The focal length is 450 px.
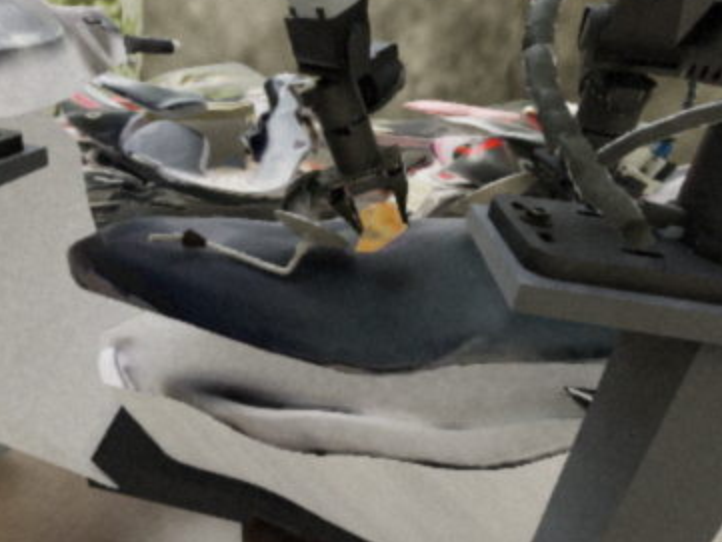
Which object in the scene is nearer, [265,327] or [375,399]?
[265,327]

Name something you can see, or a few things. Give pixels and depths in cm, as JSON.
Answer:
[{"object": "orange sponge", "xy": [387, 221], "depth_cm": 58.6}]

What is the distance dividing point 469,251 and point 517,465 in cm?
25.0

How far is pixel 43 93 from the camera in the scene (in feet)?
1.654

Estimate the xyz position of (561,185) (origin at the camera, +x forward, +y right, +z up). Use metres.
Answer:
(0.554, 0.219, 0.105)

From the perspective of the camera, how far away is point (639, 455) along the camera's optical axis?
25.5 centimetres

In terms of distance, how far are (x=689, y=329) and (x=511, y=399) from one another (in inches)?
18.55

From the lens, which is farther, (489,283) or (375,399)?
(375,399)

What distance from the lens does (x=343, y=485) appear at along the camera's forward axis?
0.643m

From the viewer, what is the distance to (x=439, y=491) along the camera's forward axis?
2.069 feet

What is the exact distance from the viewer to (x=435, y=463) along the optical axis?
0.600 meters

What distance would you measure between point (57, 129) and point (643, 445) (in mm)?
881

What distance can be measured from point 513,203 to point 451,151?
2030 mm

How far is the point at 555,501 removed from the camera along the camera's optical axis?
327 millimetres

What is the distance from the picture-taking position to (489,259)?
0.220 meters

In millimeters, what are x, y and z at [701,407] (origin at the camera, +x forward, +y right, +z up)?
(236, 140, -53)

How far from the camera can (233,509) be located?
86.0 centimetres

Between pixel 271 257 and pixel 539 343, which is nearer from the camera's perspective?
pixel 539 343
